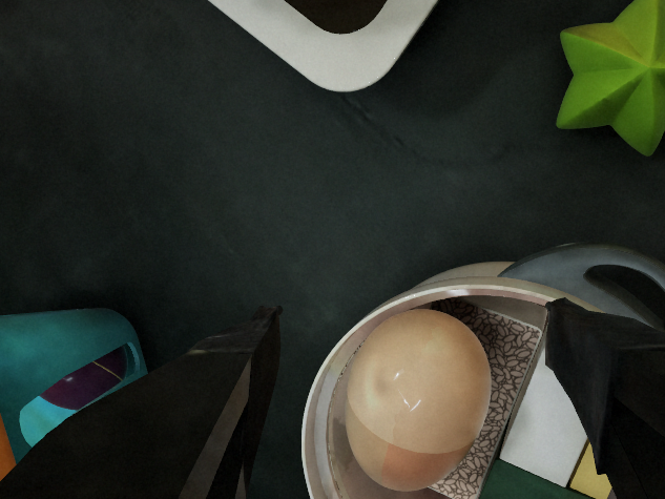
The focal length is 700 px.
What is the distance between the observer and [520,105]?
232mm

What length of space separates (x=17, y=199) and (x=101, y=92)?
0.223ft

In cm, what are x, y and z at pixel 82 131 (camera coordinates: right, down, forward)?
(-10.5, -4.9, 29.6)

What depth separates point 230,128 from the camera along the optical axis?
271mm

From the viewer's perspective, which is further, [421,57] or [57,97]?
[57,97]

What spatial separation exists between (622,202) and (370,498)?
5.19 inches

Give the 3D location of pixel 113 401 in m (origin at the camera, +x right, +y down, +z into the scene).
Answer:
(-0.029, 0.020, 0.094)

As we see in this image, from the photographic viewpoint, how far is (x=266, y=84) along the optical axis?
262 mm

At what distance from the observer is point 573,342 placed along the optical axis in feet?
0.44

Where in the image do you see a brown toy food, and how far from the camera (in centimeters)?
(425,372), 19.0 centimeters

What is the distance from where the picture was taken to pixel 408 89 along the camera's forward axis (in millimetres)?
244

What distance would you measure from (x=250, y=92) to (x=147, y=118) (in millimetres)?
47

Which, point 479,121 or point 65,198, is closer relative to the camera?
point 479,121

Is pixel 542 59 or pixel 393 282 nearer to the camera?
pixel 542 59

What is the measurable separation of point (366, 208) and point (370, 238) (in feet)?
0.04

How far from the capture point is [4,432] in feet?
0.61

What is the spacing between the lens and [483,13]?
230 millimetres

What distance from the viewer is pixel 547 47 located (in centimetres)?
22.5
